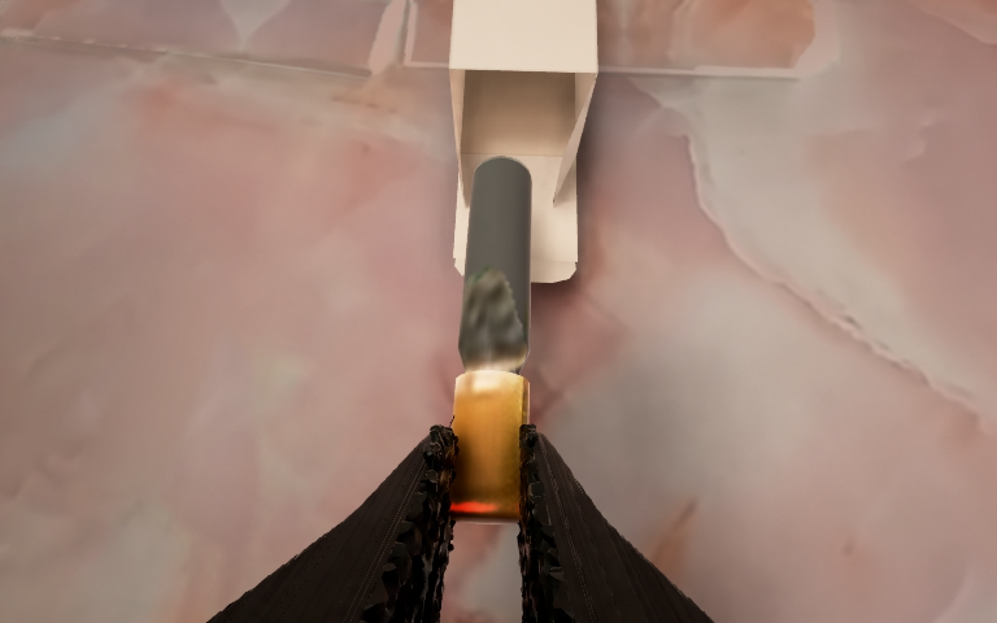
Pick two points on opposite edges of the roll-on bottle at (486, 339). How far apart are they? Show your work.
Real size: about 1.6 cm
Edge pixels: (458, 337), (529, 343)
Apparent size = sqrt((529 - 458)^2 + (343 - 337)^2) = 71 px
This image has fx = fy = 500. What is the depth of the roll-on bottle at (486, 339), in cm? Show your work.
Distance from the camera = focal length * real size / apparent size = 500 * 1.6 / 71 = 11.3 cm
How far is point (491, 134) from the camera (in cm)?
17.5
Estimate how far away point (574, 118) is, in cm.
17.7
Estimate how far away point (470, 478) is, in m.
0.094
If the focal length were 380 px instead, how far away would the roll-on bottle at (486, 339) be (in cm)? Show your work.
Distance from the camera = focal length * real size / apparent size = 380 * 1.6 / 71 = 8.6 cm
